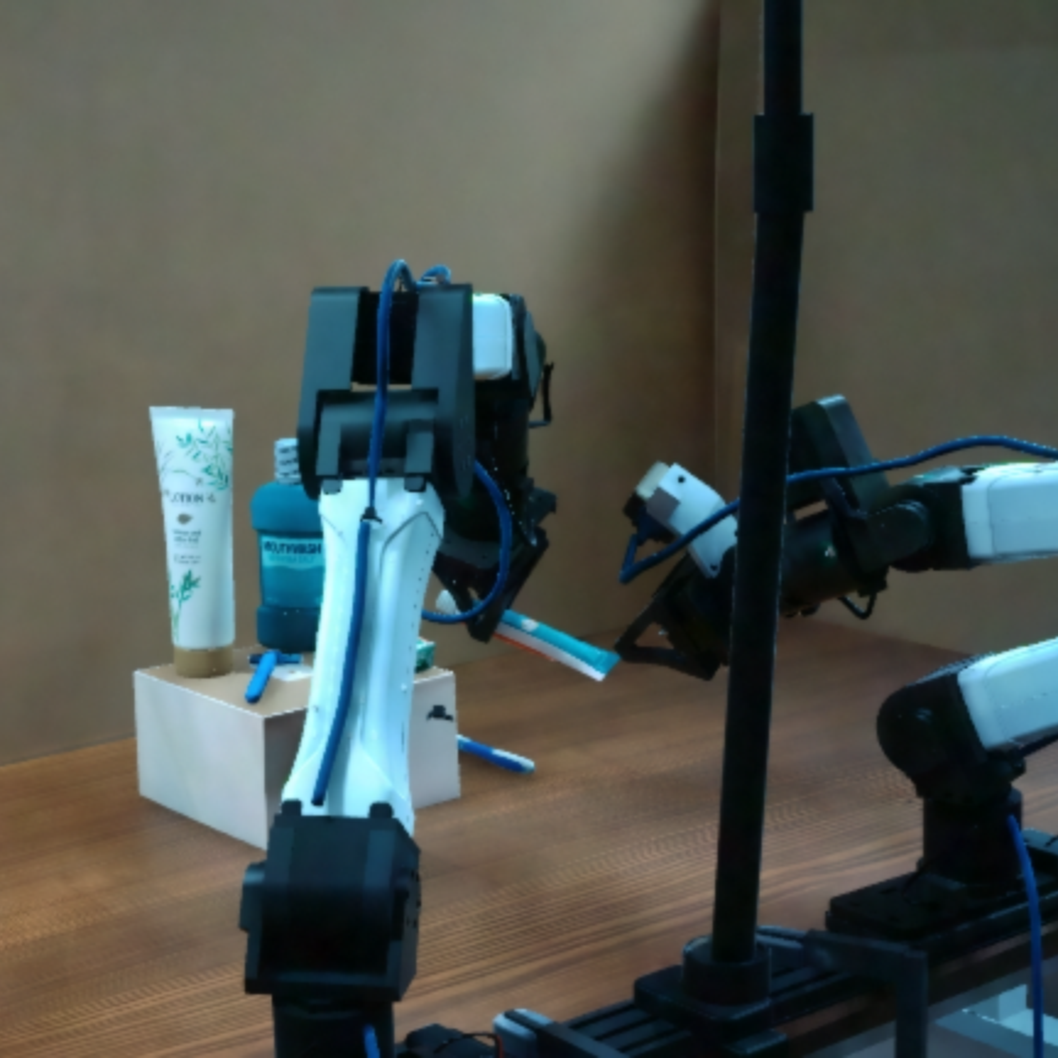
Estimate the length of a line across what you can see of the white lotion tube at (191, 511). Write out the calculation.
Actual size ≈ 18.6 cm
Endpoints: (191, 409), (193, 648)
Apparent size = √((193 - 191)² + (648 - 409)²) = 239 px
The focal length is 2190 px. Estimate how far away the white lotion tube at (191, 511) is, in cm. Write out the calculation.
Depth = focal length · actual size / apparent size = 2190 · 18.6 / 239 = 170.4 cm
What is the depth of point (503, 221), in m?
2.10
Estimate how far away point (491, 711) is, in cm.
196.6
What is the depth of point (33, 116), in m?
1.79
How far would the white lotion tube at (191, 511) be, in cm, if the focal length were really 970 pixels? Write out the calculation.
Depth = focal length · actual size / apparent size = 970 · 18.6 / 239 = 75.5 cm
